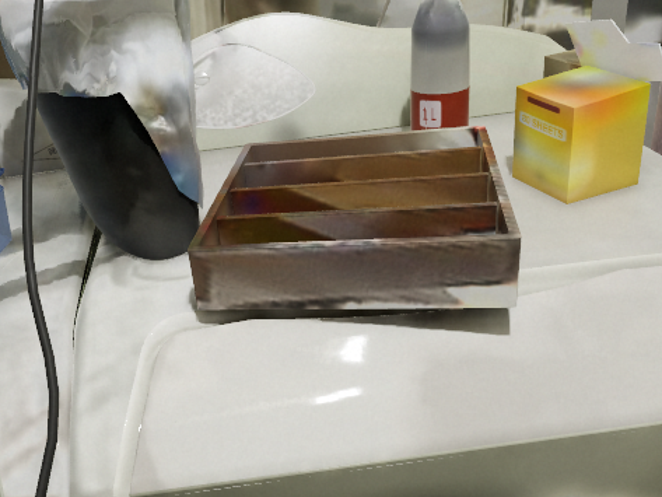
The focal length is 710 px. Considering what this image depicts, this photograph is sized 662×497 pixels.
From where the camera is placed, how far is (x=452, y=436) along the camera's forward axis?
0.588 meters

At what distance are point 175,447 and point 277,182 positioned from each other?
327mm

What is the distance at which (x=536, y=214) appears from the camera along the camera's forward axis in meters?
0.757

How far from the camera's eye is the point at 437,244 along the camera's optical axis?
58.0cm

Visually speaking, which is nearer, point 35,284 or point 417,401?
point 35,284

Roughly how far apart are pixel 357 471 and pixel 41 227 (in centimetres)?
48.6

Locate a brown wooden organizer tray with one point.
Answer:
(245, 252)

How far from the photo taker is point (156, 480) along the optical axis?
0.562 meters

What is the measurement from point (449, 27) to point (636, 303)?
388mm

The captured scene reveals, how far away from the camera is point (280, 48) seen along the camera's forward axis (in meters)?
1.032

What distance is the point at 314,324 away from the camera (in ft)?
2.067

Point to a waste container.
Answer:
(118, 121)

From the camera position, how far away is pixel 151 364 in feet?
2.036

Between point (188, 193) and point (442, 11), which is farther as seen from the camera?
point (442, 11)

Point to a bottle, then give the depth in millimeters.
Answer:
(437, 41), 853 millimeters

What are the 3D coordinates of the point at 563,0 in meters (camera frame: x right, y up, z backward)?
(0.448, 0.480, -1.410)

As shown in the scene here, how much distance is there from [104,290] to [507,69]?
2.269 feet

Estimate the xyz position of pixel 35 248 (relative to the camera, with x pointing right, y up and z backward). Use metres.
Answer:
(-0.331, 0.000, -0.771)

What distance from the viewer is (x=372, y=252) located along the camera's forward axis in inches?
23.18

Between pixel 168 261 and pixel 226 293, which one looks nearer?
pixel 226 293
